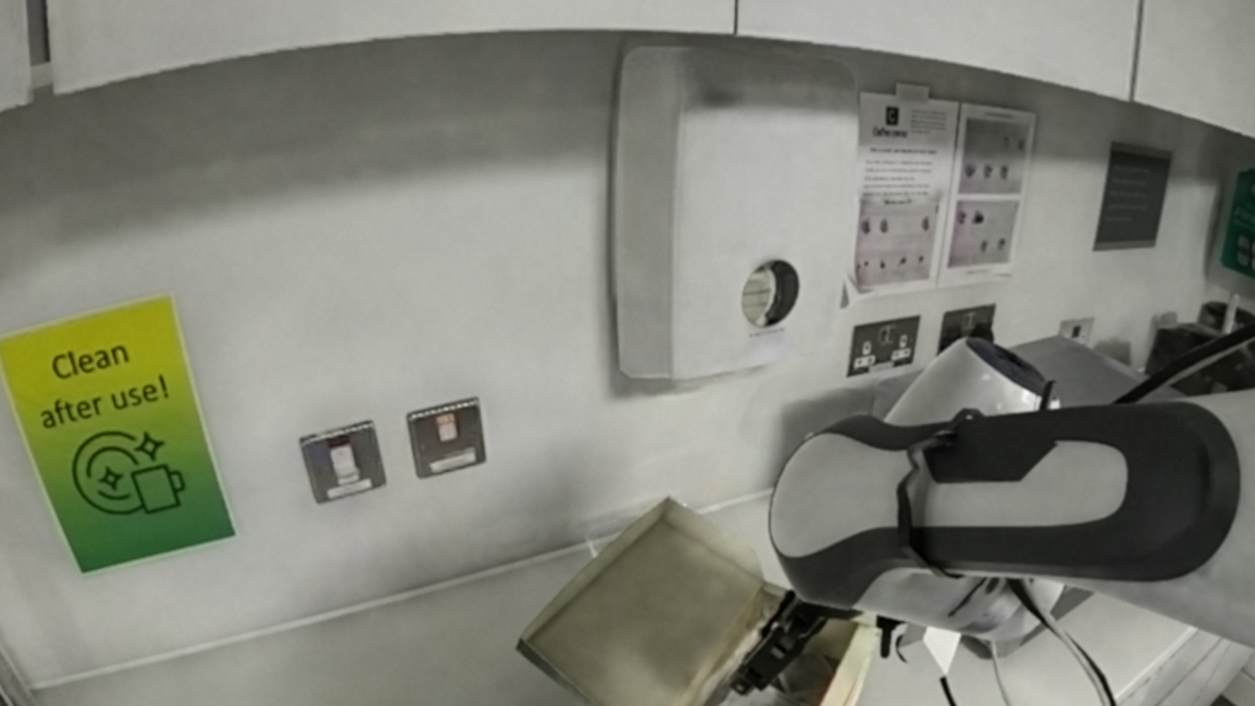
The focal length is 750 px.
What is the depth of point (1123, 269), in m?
1.40
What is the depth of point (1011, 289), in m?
1.22
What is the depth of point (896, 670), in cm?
81.3
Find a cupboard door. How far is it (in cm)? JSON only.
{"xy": [1210, 54], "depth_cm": 78.6}
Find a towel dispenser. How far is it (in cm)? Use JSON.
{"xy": [716, 134], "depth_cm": 68.4}
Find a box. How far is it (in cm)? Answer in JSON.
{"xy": [665, 580], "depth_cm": 73.2}
